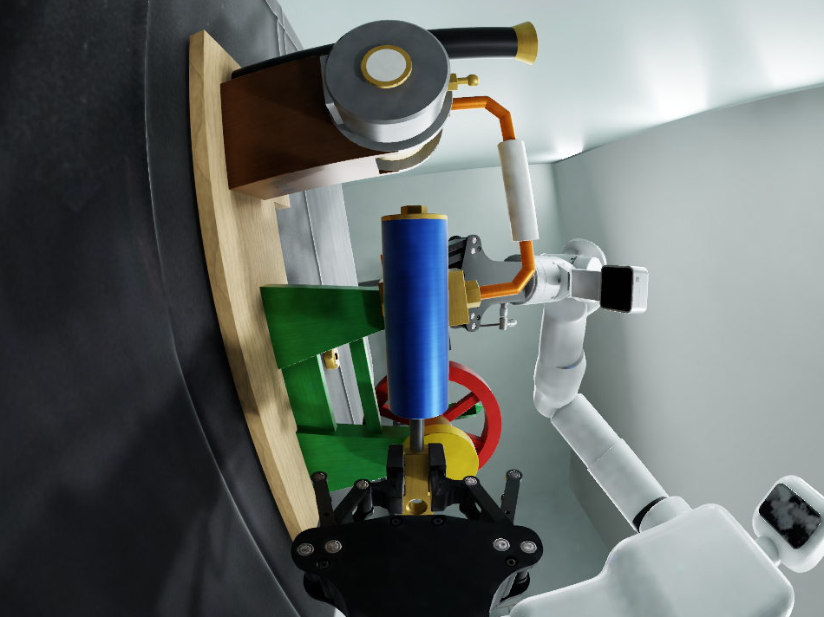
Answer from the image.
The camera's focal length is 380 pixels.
The side-to-side move that centers the gripper on the pipe is 54 mm right.
The alignment correction needed for the boiler in the gripper's frame is 23 mm left and 172 mm up.
Only counting the approach direction, the pipe is forward of the fingertip plane by 74 mm.
The TCP, moving up or down in the tool frame to center on the pipe, needs to go 145 mm up.
The approach depth from the fingertips to the boiler is about 23 mm.
